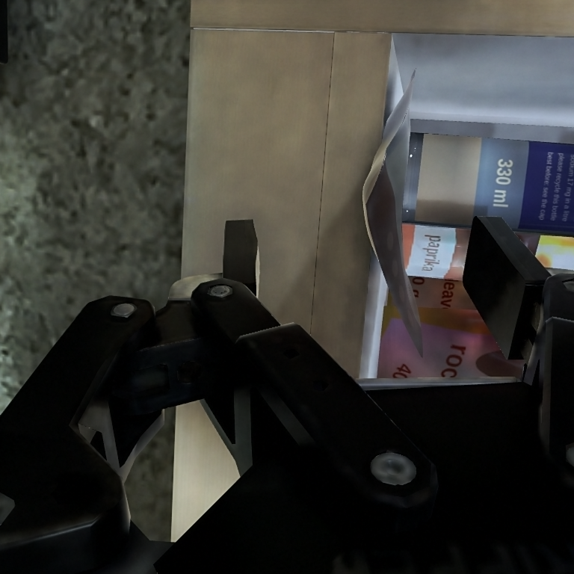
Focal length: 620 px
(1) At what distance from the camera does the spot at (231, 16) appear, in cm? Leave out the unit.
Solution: 20.2
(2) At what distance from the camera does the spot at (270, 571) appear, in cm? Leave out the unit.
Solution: 7.2
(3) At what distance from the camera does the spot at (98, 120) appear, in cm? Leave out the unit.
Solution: 51.1
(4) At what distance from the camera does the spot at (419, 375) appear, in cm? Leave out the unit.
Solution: 36.9
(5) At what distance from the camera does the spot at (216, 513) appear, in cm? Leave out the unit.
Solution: 8.1
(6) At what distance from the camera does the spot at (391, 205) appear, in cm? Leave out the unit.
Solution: 17.5
